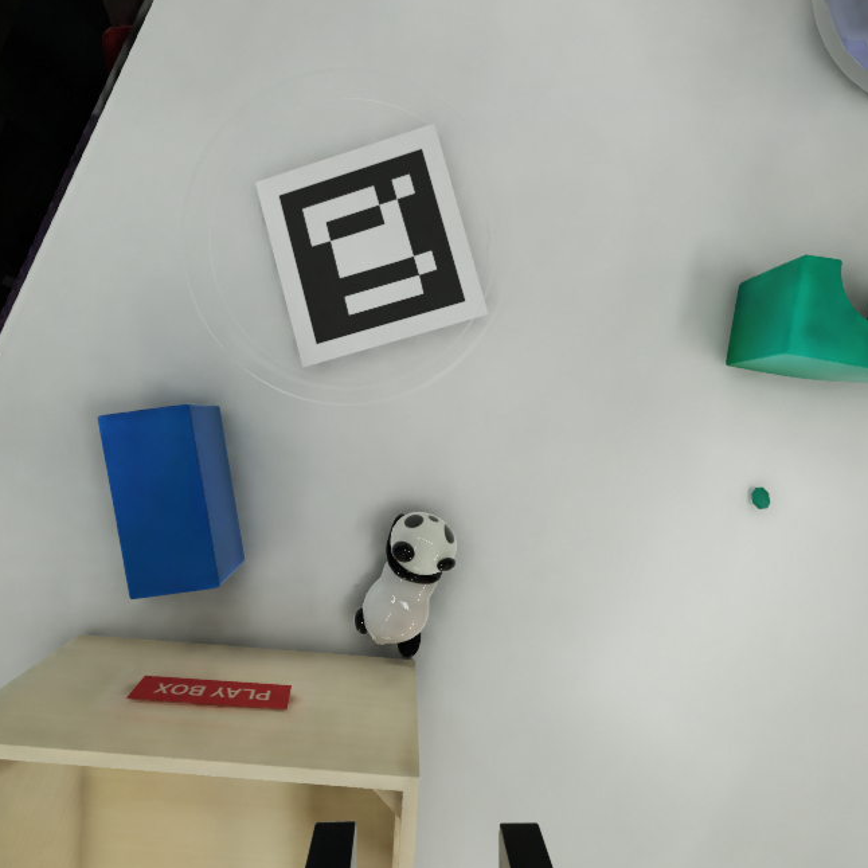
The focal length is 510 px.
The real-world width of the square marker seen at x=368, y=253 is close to 11.8 centimetres.
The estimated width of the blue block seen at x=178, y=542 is 3.9 centimetres.
